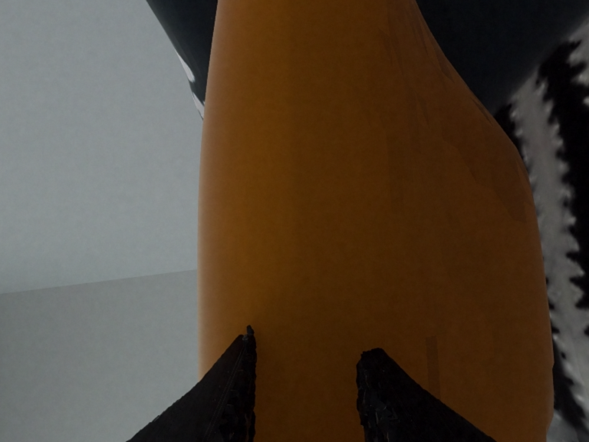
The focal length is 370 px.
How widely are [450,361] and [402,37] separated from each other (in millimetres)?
93

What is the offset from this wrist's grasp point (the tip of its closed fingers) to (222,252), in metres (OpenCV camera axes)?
(-0.023, -0.025, 0.001)

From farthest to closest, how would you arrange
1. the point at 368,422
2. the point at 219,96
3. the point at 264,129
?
the point at 219,96, the point at 264,129, the point at 368,422

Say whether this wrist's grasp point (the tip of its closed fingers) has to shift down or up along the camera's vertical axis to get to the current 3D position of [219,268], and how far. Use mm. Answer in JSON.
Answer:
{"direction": "up", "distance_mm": 20}

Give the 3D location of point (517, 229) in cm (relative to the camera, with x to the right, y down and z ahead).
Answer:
(8.8, 0.3, 14.4)

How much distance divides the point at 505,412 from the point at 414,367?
59 millimetres

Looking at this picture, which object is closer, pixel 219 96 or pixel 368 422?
pixel 368 422

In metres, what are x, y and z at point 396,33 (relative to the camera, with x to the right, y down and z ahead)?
(0.028, -0.052, 0.102)

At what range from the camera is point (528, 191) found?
6.32 inches

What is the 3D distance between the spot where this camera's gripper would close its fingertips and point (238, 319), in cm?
2.1

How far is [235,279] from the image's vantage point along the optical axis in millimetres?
95

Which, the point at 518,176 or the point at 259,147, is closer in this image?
the point at 259,147

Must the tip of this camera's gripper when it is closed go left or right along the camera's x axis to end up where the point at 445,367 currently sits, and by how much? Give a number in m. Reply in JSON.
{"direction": "right", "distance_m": 0.039}

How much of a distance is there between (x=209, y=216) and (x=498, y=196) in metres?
0.106

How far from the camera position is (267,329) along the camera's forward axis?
0.274 ft

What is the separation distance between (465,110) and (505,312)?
0.073m

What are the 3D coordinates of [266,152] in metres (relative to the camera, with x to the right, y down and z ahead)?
(-0.007, -0.016, 0.088)

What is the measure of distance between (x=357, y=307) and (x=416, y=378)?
0.026m

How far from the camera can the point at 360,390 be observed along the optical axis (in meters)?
0.076

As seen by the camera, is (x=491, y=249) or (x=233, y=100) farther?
(x=491, y=249)

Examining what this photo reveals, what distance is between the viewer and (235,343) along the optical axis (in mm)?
85

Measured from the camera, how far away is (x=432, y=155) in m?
0.110

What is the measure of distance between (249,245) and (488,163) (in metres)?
0.099

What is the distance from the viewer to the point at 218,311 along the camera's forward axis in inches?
4.10

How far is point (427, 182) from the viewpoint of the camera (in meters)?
0.105

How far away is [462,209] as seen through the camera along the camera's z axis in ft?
0.391

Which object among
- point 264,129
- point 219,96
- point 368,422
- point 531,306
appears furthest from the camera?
point 531,306
